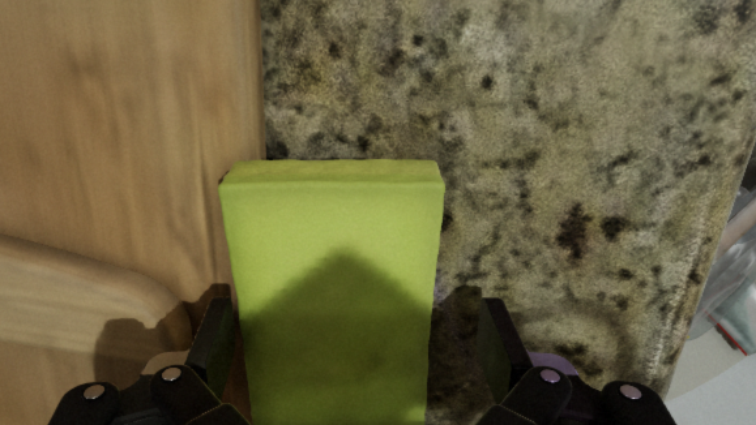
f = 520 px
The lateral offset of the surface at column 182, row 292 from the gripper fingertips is 6.7 cm to the left.
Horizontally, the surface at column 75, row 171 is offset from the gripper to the left.
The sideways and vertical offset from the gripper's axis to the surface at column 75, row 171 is 10.2 cm to the left and 4.6 cm up.
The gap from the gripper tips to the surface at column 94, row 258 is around 10.3 cm.
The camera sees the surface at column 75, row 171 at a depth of 19.0 cm.
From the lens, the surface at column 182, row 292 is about 20.3 cm away.
